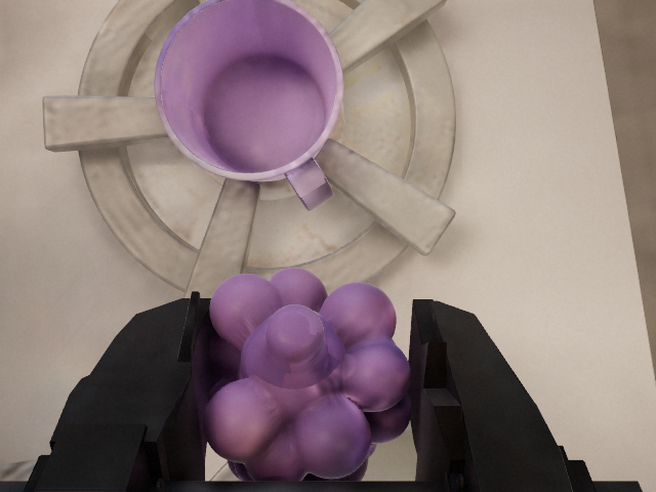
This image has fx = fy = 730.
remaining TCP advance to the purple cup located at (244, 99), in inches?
4.8 inches.
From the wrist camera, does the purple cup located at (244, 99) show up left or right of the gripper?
Left.
